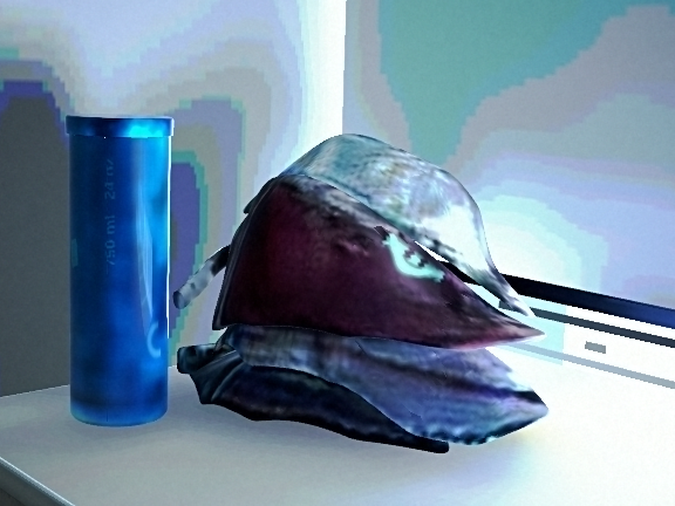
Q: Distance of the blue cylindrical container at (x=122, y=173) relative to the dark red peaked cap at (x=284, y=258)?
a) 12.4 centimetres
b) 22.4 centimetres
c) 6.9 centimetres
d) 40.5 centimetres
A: a
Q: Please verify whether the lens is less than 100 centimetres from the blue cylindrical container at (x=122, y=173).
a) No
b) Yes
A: b
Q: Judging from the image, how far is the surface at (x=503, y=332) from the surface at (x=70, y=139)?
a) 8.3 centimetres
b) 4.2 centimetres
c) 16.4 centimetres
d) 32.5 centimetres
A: d
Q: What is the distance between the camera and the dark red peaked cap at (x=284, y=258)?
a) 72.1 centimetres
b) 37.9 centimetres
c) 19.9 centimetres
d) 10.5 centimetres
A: a
